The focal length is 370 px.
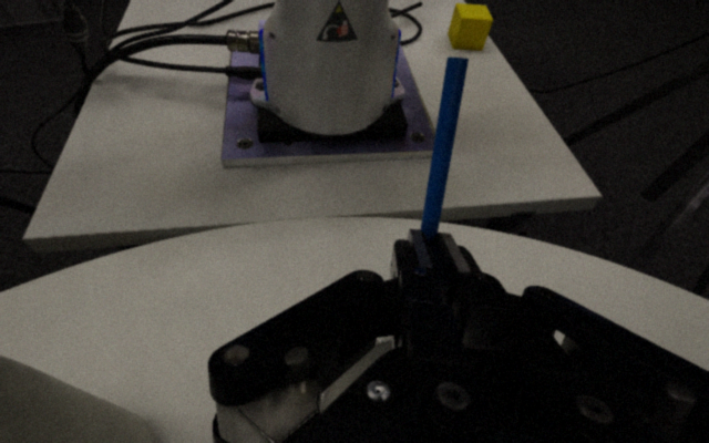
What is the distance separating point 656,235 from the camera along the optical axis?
0.554m

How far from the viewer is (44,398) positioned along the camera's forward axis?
0.148 metres

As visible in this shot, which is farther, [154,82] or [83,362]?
[154,82]

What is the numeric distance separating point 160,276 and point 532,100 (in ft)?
1.724

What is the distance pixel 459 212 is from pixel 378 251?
0.115 metres

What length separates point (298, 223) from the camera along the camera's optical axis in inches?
14.47

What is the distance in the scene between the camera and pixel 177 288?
1.044 feet

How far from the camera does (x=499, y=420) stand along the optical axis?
0.074 m

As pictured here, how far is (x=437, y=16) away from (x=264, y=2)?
31.2 centimetres

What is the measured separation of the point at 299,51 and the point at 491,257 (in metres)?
0.271

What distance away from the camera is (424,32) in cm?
63.1

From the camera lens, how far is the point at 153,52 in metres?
0.536

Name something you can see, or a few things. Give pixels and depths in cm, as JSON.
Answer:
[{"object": "blue straw", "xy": [451, 76], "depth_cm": 13.5}, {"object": "yellow block", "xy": [473, 33], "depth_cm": 58.2}]

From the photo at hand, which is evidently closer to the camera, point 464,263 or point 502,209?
point 464,263

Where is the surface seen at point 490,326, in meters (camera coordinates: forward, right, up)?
(0.099, 0.036, -0.028)

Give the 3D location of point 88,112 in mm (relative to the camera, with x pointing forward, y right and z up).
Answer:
(449, -325, 133)

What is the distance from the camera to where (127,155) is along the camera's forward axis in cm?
41.0

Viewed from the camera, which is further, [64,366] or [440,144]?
[64,366]
